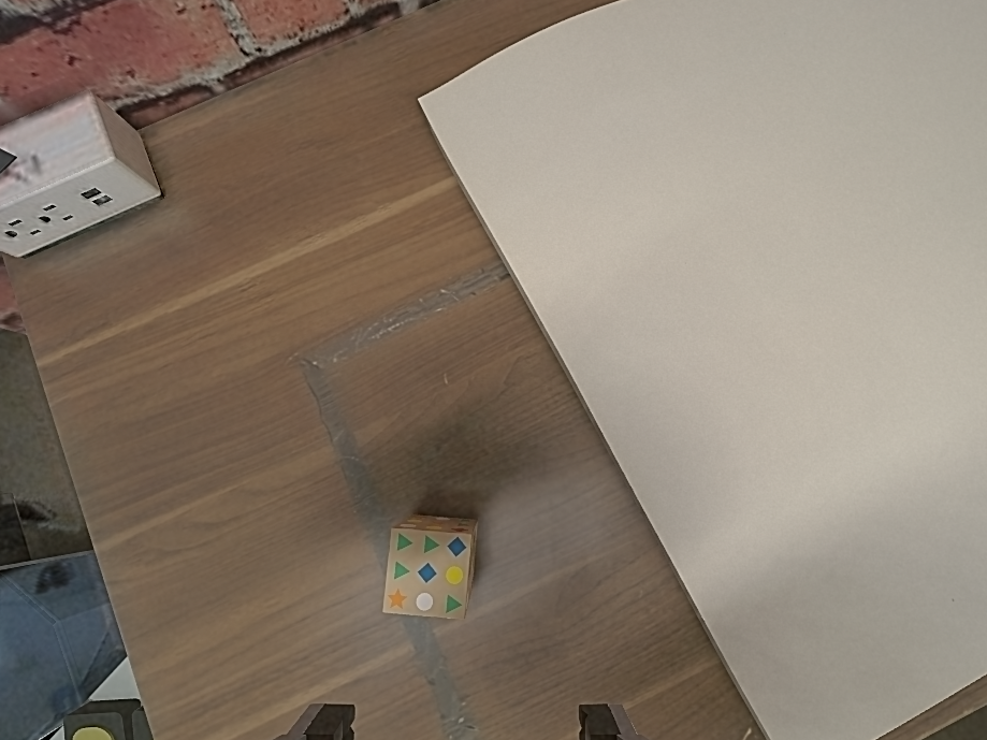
Query: Tell me how the hand must move, in its own frame, to be at the cube @ (443, 564). (in millimeters) Format: JSON Use signs: + is right and up and forward.
Result: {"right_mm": -26, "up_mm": 23, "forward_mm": 113}
Query: In this picture, the spot at (777, 653) is left of the gripper or right? Format: JSON
Result: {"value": "right"}
Query: What's the sideways correction so the jaws line up with the spot at (810, 299)? (in millimeters) Format: JSON Count right as positive.
Result: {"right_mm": 265}
Query: What advance is still needed to bring the fingertips level with the spot at (126, 404)? (in millimeters) Format: JSON
Result: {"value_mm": 171}
